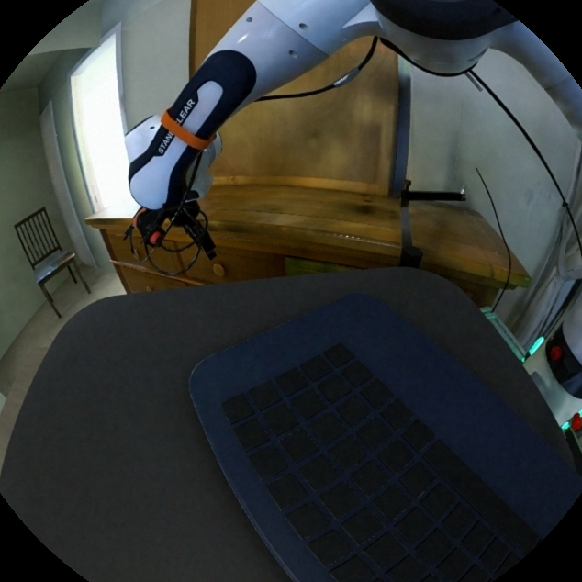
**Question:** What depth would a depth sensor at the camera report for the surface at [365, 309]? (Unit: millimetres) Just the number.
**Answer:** 196

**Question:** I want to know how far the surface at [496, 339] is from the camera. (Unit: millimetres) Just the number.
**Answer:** 184

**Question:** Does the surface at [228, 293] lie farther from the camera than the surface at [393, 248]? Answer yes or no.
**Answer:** no

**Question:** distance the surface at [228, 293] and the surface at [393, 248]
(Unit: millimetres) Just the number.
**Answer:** 390

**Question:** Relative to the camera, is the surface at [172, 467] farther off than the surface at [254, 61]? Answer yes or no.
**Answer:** no

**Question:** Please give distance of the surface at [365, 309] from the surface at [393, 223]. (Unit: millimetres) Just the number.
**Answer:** 476

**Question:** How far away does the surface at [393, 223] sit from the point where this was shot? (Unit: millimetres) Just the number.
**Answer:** 581

